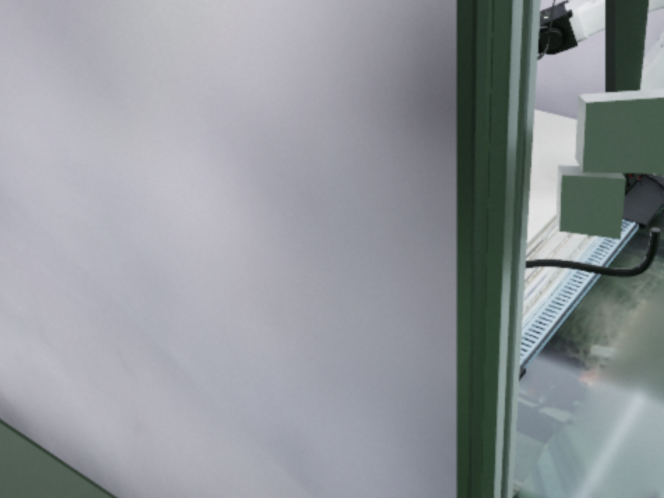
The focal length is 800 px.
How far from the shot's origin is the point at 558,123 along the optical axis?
1695mm

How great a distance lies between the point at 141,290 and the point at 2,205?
0.653 ft

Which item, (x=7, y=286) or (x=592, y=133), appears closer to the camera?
(x=592, y=133)

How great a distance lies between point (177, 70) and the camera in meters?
0.56

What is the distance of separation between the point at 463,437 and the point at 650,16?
1303 millimetres

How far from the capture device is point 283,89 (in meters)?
0.50

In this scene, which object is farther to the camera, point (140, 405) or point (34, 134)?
point (140, 405)

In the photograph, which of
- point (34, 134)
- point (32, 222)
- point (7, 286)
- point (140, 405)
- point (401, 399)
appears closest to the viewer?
point (401, 399)

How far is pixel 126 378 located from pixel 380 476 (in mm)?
333

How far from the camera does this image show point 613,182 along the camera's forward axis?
1.227 ft

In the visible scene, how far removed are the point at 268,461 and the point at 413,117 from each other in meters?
0.42

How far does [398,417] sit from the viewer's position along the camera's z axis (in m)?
0.59

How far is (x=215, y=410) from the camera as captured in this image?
773 mm

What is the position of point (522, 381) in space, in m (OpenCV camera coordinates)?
(0.259, 0.180, 1.067)

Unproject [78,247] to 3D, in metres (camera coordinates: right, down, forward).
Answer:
(-0.230, -0.002, 0.785)

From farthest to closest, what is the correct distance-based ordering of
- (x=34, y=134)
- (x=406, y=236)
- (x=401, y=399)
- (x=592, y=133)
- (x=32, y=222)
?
(x=32, y=222) → (x=34, y=134) → (x=401, y=399) → (x=406, y=236) → (x=592, y=133)

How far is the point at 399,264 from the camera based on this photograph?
1.668 ft

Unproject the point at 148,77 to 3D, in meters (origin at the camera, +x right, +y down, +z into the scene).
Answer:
(-0.126, -0.120, 0.584)

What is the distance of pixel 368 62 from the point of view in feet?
1.46

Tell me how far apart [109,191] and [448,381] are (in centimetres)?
33.6

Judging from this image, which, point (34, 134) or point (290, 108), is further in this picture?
point (34, 134)

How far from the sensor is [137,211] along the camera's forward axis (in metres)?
0.68

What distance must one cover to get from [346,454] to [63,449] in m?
0.57
